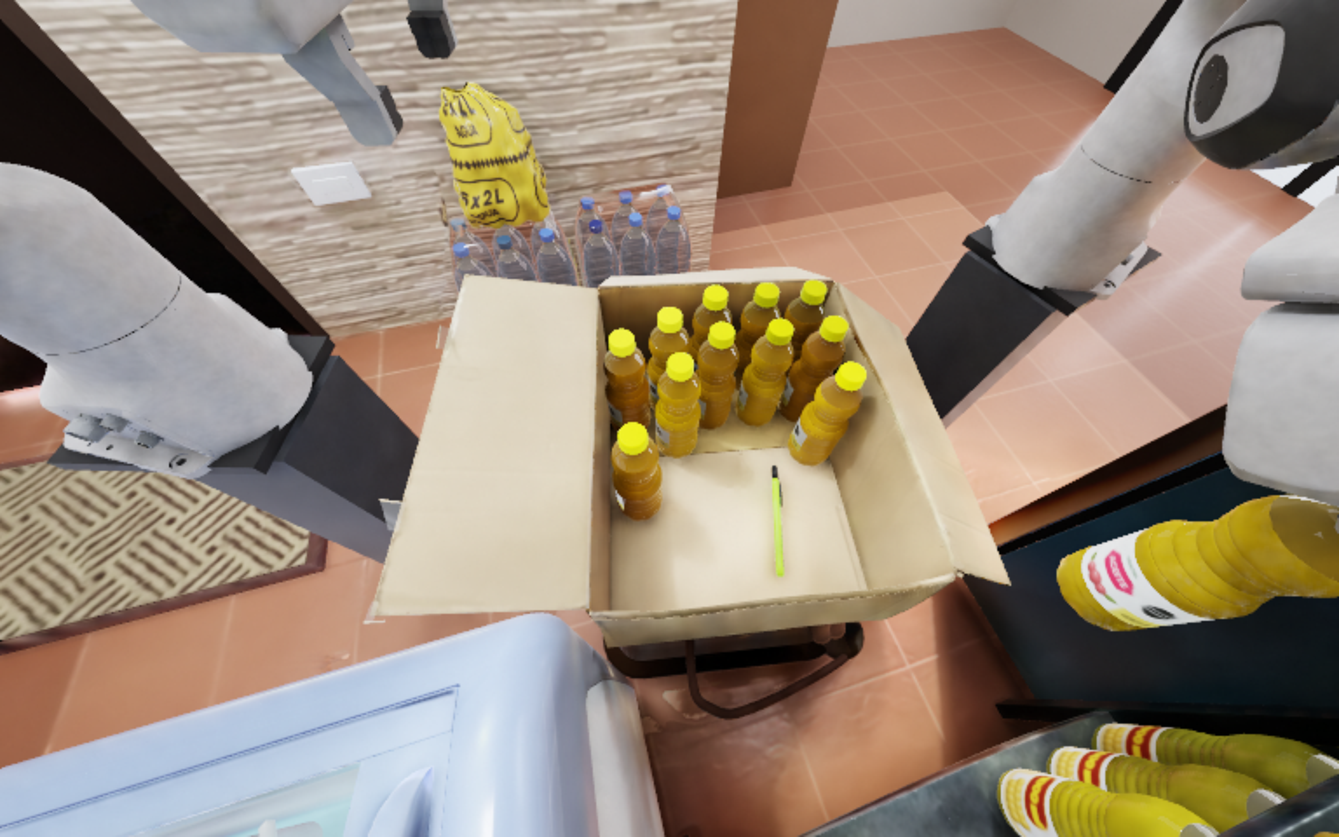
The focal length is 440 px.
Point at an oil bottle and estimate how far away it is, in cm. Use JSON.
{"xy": [1177, 574], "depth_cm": 28.6}
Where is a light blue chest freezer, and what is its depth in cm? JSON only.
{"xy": [548, 705], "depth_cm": 22.3}
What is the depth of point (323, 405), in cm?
50.6
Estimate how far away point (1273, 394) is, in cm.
18.0
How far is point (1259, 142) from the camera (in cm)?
22.6
